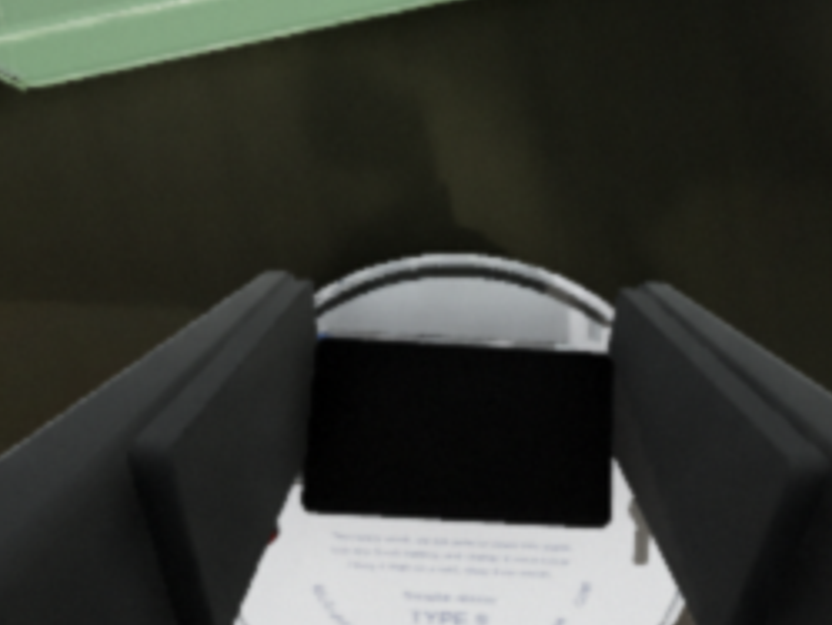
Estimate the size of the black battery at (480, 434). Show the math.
Actual size ~ 4.3 cm
Opposite edges: (308, 424), (614, 442)
Size in the image = sqrt((614 - 308)**2 + (442 - 424)**2) = 307 px
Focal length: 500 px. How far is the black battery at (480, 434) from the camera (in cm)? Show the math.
Depth = focal length * actual size / size in the image = 500 * 4.3 / 307 = 7.0 cm
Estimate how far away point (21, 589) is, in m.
0.03
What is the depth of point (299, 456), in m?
0.07
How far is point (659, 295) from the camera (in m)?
0.07
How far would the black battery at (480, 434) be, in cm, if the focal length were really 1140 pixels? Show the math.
Depth = focal length * actual size / size in the image = 1140 * 4.3 / 307 = 16.0 cm
